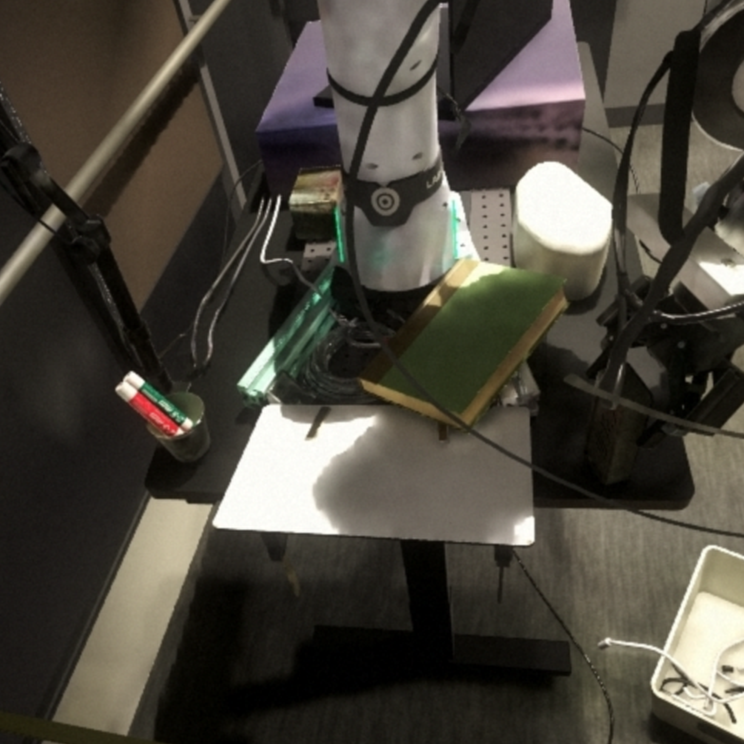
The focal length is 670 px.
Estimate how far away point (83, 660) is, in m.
1.764
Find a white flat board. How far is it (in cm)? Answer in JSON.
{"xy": [392, 450], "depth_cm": 70.0}
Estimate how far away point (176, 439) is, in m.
0.755
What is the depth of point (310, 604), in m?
1.747
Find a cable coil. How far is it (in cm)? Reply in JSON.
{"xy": [348, 333], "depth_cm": 86.3}
